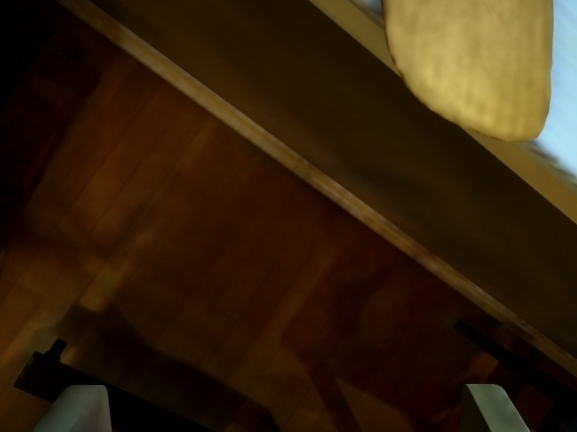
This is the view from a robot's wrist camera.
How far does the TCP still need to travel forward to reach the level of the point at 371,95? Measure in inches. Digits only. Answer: 11.8
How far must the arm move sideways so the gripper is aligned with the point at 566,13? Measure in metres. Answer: right: 0.101
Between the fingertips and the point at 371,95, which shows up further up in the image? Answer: the point at 371,95
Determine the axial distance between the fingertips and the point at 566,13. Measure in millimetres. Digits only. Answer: 99
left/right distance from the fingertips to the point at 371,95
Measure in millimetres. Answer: right: 54
